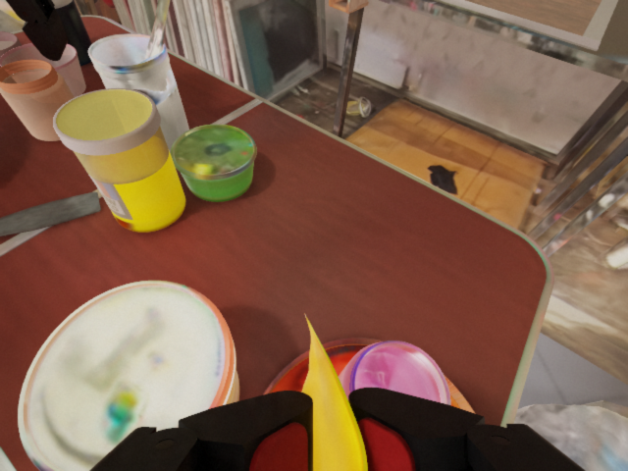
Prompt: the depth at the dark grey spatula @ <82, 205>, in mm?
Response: That's 455 millimeters.

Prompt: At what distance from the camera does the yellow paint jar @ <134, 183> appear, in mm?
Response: Around 368 millimeters.

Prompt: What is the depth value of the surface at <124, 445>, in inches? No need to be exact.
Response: I'd estimate 4 inches.

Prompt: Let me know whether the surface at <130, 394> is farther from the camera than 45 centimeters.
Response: No

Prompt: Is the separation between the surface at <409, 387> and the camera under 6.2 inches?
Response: No

